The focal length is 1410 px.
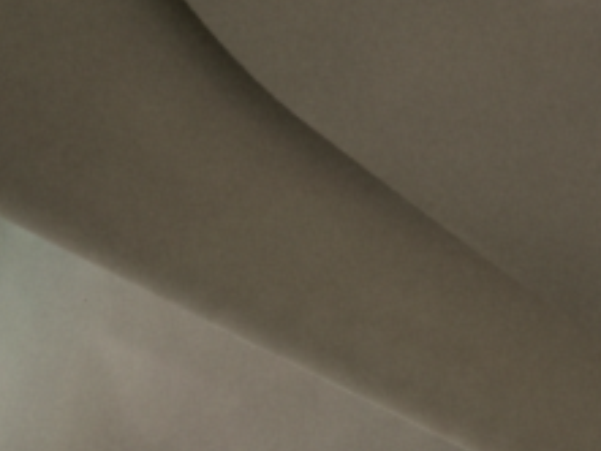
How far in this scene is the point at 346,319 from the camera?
386mm

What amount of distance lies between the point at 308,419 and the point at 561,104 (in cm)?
29.6

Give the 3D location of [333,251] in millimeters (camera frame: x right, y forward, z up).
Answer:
(9, 366, -7)

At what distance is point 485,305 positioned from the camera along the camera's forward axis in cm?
39.2

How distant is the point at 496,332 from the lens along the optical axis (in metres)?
0.400

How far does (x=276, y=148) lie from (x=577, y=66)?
0.078 meters

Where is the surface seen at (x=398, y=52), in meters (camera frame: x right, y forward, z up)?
(0.023, 0.328, 0.040)

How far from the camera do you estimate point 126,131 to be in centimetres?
33.0

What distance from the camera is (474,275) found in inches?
15.16

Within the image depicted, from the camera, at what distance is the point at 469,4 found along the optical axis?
0.343 meters

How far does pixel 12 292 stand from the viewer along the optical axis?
0.837 metres

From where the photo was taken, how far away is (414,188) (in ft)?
1.056

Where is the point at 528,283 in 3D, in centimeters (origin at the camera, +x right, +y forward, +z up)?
(5.4, 33.1, -1.4)

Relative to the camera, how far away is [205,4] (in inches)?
11.99
